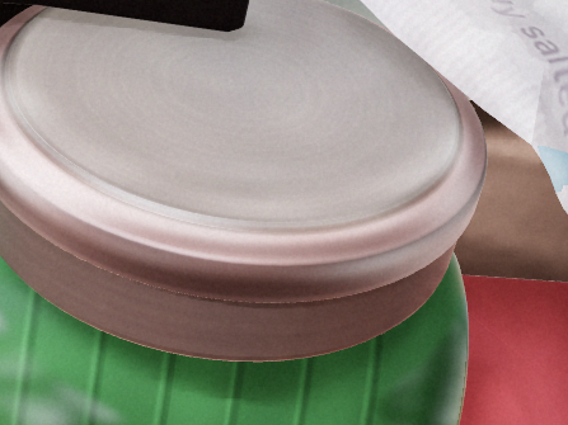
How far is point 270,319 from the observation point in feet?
0.480

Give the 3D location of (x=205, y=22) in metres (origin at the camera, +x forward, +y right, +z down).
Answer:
(0.172, -0.011, -0.027)

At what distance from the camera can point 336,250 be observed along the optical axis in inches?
5.65

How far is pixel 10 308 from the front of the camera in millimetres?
161

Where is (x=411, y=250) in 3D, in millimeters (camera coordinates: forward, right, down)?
(148, 16, 5)

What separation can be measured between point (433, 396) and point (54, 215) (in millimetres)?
62

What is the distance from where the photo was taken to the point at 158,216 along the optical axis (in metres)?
0.141

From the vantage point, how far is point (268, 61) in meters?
0.173

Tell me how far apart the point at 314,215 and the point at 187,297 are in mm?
18

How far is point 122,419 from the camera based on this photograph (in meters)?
0.163

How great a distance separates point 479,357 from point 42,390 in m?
0.078

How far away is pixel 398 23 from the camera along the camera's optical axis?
0.171 metres

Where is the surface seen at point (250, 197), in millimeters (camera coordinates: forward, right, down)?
(146, -4, -2)

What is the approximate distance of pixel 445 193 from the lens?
0.511 feet

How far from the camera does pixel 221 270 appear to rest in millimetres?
139
